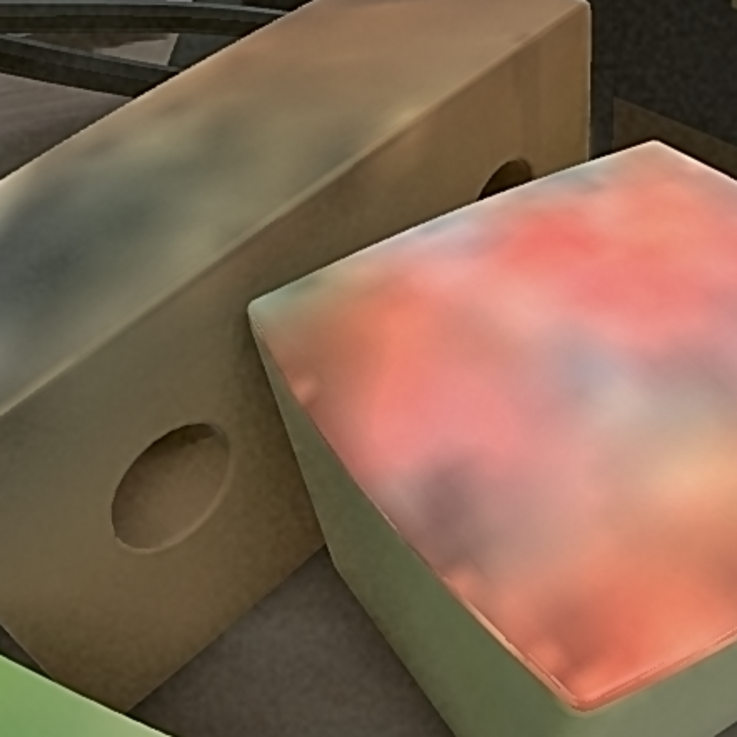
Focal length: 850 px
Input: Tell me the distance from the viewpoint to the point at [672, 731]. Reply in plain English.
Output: About 80 mm.
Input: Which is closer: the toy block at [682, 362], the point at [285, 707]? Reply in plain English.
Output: It looks like the toy block at [682, 362] is nearer.
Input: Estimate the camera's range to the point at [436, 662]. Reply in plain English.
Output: 93 mm or so.
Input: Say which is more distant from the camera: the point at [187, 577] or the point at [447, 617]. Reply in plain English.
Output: That would be the point at [187, 577].
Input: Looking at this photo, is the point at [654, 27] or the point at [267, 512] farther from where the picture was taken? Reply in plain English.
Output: The point at [654, 27] is deeper.
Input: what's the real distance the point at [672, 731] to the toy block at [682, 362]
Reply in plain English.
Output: Roughly 39 mm.
